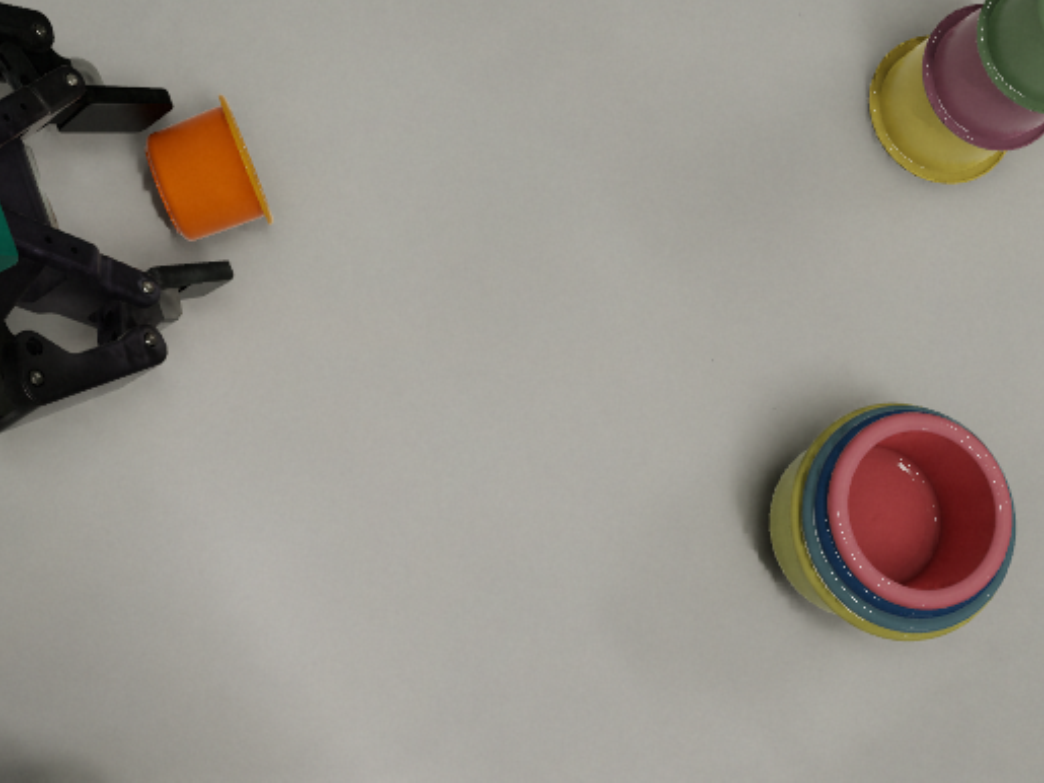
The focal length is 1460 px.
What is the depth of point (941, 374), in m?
0.592
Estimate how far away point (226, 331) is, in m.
0.547
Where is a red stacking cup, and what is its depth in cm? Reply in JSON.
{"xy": [901, 516], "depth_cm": 55.2}
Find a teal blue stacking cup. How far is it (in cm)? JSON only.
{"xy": [880, 621], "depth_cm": 51.3}
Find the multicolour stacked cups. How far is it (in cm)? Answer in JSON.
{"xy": [797, 556], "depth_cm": 52.2}
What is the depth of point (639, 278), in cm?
57.8
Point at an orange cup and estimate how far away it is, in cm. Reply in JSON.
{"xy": [195, 193], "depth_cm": 51.4}
